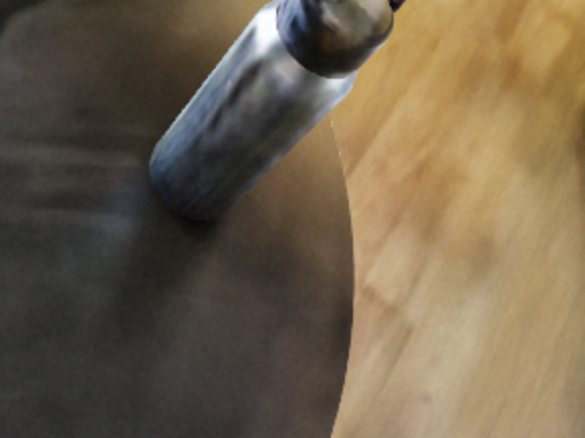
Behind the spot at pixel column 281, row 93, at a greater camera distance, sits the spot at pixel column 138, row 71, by 19.0 cm.
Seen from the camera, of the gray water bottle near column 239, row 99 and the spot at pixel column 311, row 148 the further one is the spot at pixel column 311, row 148.
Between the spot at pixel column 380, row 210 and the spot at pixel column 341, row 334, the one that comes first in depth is the spot at pixel column 341, row 334.
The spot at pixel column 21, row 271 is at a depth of 67.1 cm.
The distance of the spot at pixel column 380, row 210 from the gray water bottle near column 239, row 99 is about 137.4 cm.
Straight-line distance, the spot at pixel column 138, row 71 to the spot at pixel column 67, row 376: 30.5 cm.
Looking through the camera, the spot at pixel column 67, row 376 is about 65.3 cm away.
